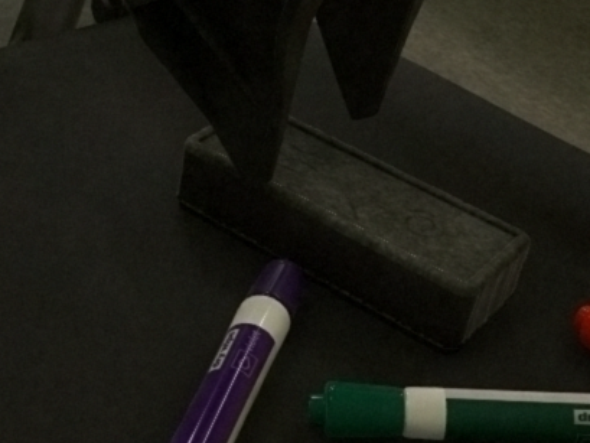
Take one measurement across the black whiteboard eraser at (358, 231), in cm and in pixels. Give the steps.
True size ≈ 13.0 cm
Edges: (184, 145), (506, 304)
Size in pixels = √((506 − 184)² + (304 − 145)²) = 359 px
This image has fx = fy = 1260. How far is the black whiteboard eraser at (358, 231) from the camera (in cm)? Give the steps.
Distance = focal length × true size ÷ size in pixels = 1260 × 13.0 ÷ 359 = 45.6 cm
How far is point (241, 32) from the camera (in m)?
0.42
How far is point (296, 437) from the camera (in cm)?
39.3
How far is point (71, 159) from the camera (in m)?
0.51
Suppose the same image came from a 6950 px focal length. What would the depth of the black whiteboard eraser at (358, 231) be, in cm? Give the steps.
Distance = focal length × true size ÷ size in pixels = 6950 × 13.0 ÷ 359 = 251.7 cm
